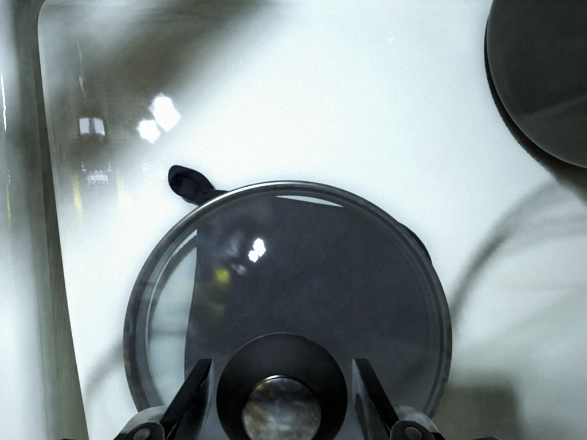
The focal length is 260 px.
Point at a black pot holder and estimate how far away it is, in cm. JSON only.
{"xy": [185, 182], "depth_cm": 15.6}
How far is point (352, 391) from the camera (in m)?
0.117
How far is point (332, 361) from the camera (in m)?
0.104
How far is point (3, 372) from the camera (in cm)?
14.1
